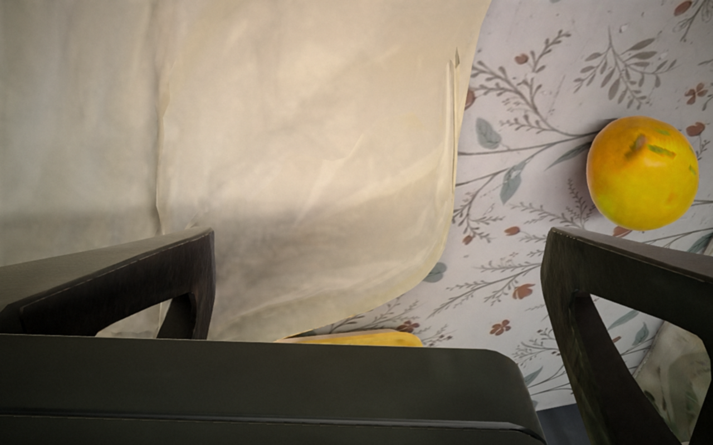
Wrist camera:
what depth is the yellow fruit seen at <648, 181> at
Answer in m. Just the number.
0.253
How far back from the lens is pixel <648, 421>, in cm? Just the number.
10.0
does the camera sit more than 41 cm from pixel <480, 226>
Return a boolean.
False
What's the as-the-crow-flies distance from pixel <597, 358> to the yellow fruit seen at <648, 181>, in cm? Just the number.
17.3
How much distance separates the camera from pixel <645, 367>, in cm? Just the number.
48.9
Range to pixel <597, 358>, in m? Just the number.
0.108
